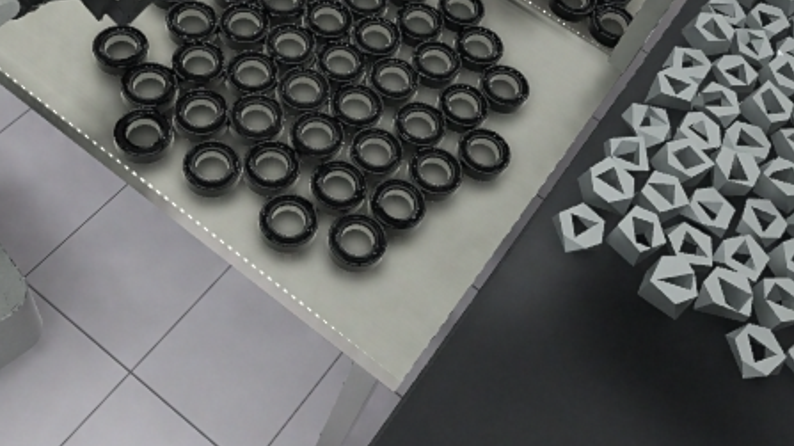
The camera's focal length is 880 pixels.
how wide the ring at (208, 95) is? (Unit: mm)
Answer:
72mm
